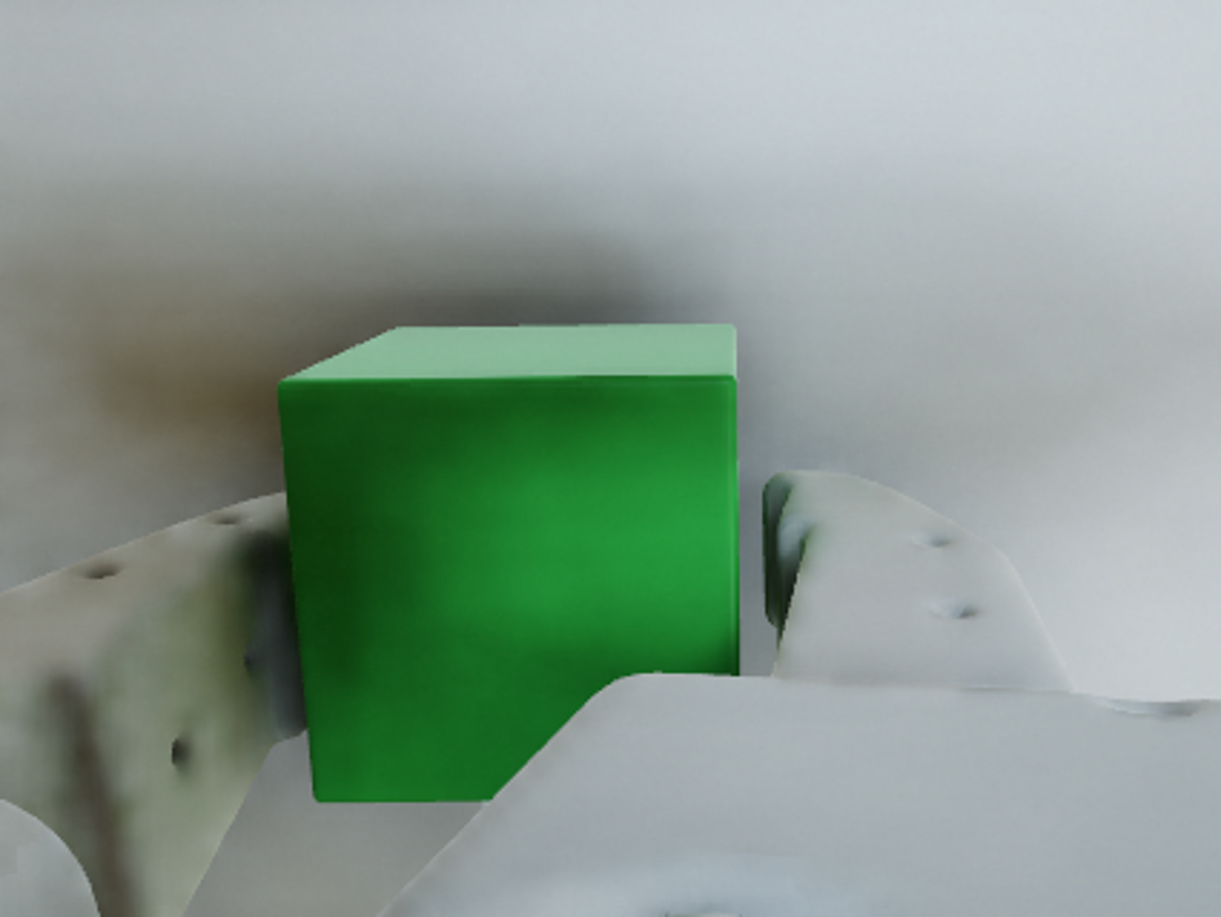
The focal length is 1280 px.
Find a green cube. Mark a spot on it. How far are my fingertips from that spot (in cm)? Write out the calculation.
Where the fingertips would meet: at (619, 520), depth: about 9.5 cm
Green cube: at (434, 520), depth: about 7.1 cm
Ahead = object depth - fingertip depth = 7.1 - 9.5 = -2.4 cm
Right of the fingertips: about -0.8 cm
Down from the fingertips: about -0.1 cm
Straight-line distance = sqrt(ahead^2 + right^2 + down^2) = sqrt((-2.4)^2 + (-0.8)^2 + (-0.1)^2) = 2.5 cm
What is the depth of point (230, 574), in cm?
7.2
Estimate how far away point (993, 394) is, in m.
0.105
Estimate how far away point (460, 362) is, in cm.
7.5
